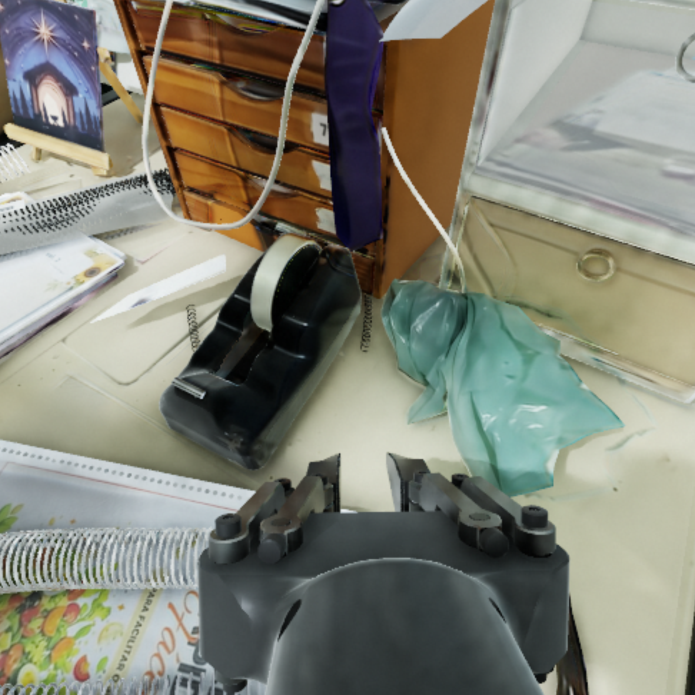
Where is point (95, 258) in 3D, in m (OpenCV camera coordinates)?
(-0.265, -0.094, 0.485)

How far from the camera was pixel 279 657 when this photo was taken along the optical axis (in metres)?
0.080

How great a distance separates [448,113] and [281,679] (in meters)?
0.428

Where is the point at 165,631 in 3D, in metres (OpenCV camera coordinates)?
(-0.107, 0.167, 0.271)

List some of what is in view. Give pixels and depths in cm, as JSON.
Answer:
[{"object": "blue nativity picture tile", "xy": [57, 97], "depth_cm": 57.7}, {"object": "white plastic spiral coil", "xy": [85, 585], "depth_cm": 28.4}, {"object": "black tape dispenser", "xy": [226, 405], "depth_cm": 31.7}, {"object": "small wooden easel", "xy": [83, 155], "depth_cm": 58.8}, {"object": "crumpled green plastic bag", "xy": [524, 395], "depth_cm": 30.6}, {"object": "white strip", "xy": [206, 270], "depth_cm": 43.7}]

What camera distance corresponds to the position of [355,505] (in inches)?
13.27

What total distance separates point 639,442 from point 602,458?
1.46 inches

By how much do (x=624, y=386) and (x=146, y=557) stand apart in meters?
0.399

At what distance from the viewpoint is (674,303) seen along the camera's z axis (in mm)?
340

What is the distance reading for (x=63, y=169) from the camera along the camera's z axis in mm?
634

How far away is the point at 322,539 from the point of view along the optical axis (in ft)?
0.402

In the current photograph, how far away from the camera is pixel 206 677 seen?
25.7 centimetres

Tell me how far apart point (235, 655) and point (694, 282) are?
0.365 metres

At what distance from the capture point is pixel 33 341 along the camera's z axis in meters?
0.439

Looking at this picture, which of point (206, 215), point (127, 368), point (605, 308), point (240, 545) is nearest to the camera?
point (240, 545)

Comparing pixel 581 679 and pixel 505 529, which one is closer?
pixel 505 529

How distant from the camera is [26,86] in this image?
23.15 inches

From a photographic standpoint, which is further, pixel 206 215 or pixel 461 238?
pixel 206 215
